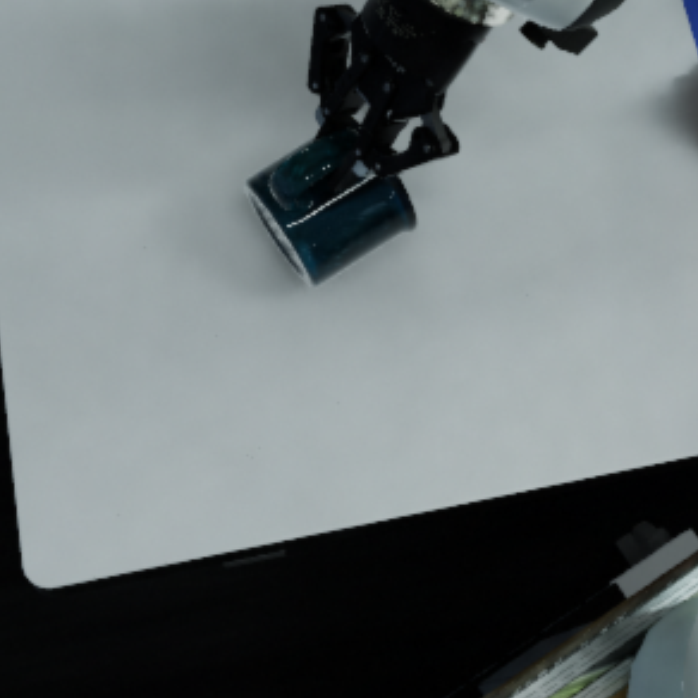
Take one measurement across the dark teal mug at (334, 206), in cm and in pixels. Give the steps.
Physical span ≈ 9.4 cm
Edges: (298, 146), (364, 257)
Span in the image = √((364 − 298)² + (257 − 146)²) = 129 px
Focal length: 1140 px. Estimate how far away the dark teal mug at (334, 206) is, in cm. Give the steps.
Depth = focal length × physical span ÷ span in the image = 1140 × 9.4 ÷ 129 = 83.1 cm
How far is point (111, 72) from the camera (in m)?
0.925
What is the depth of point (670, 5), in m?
1.017
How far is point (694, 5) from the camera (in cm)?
102.0
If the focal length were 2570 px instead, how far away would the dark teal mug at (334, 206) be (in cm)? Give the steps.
Depth = focal length × physical span ÷ span in the image = 2570 × 9.4 ÷ 129 = 187.3 cm
